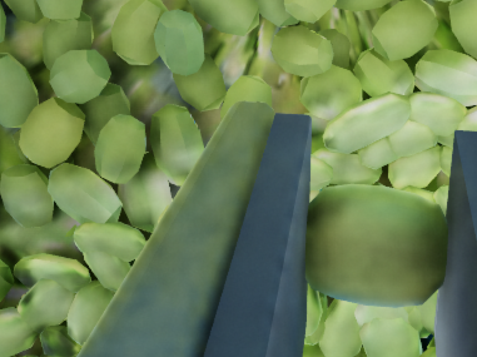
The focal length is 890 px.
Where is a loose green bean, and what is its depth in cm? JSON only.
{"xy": [356, 262], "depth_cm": 7.4}
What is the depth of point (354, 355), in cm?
18.1
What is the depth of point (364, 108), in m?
0.168
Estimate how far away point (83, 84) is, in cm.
16.0
